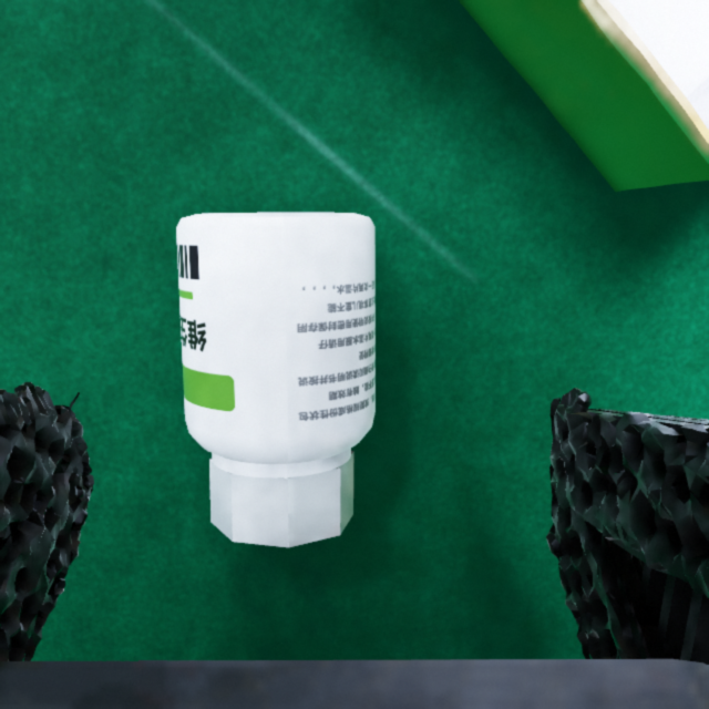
What depth does the camera see the point at x=24, y=586 at? Answer: 0.08 meters
how far away is the white pill bottle at x=259, y=316 from the camera in this shot Answer: 0.11 meters
Depth of the point at x=45, y=411 from the viewer? Answer: 0.09 meters
How far is the point at x=369, y=263 to the white pill bottle at x=259, y=316? Answer: 0.02 meters
Looking at this photo, what's the depth of the point at x=369, y=263? Answer: 0.12 meters
